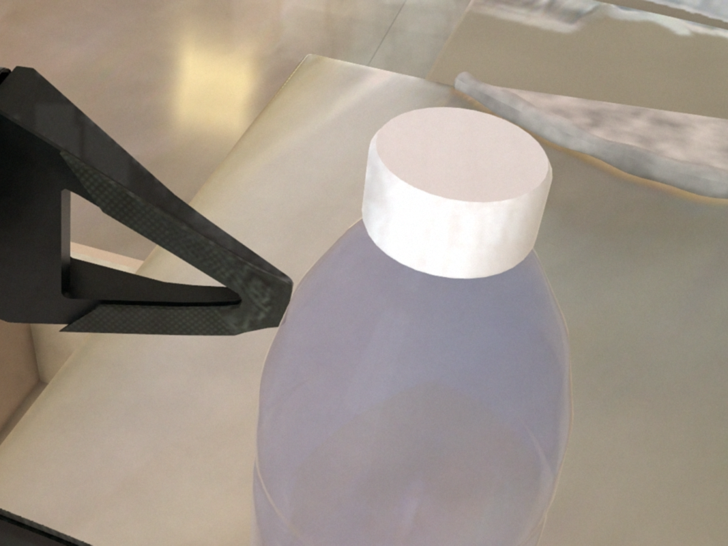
Measure how far pixel 97,150 and pixel 113,276 are from each other.
(1) 4.1 centimetres
(2) 2.0 centimetres
Answer: (1)
Compute the depth of pixel 280,287 in camera coordinates.
(1) 22.5 centimetres
(2) 10.6 centimetres
Answer: (1)
What's the camera depth reading for pixel 113,276?
(1) 50.4 centimetres
(2) 24.5 centimetres
(3) 11.9 centimetres
(4) 104.0 centimetres
Answer: (2)
How far is it from pixel 207,224 over to pixel 280,287?
(1) 2.3 centimetres
(2) 1.1 centimetres
Answer: (1)
For this image, determine the depth of pixel 207,224.
(1) 6.5 centimetres
(2) 12.1 centimetres
(3) 3.6 centimetres
(4) 22.2 centimetres
Answer: (4)
I'm trying to figure out if pixel 181,250 or pixel 410,127 is closer to the camera. Which?
(1) pixel 181,250
(2) pixel 410,127
Answer: (2)
Depth of pixel 97,150 from the viewer?
(1) 21.6 centimetres
(2) 47.3 centimetres
Answer: (1)
Let me know the depth of pixel 396,192.
(1) 14.3 centimetres
(2) 8.6 centimetres
Answer: (1)
